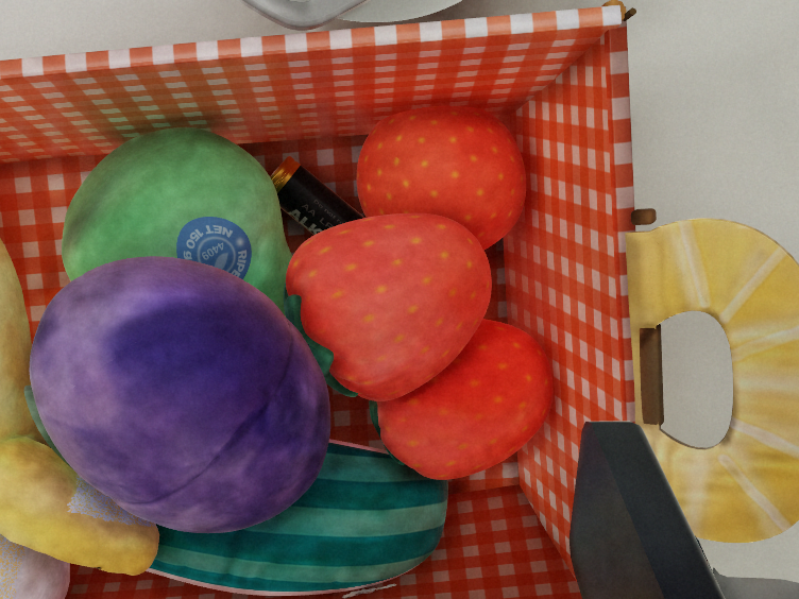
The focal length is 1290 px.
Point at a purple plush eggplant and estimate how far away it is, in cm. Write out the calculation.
Location: (217, 359)
Edge pixels: (69, 282), (291, 504)
Size in the image = √((291 - 69)² + (504 - 282)²) = 314 px
Physical size ≈ 8.0 cm
Depth = focal length × physical size / size in the image = 1290 × 8.0 / 314 = 32.9 cm
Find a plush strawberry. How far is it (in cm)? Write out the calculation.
Location: (342, 292)
Edge pixels: (347, 222), (439, 372)
Size in the image = √((439 - 347)² + (372 - 222)²) = 176 px
Physical size ≈ 4.7 cm
Depth = focal length × physical size / size in the image = 1290 × 4.7 / 176 = 34.4 cm
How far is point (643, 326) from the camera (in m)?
0.316
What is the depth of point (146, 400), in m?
0.299
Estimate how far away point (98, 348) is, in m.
0.300
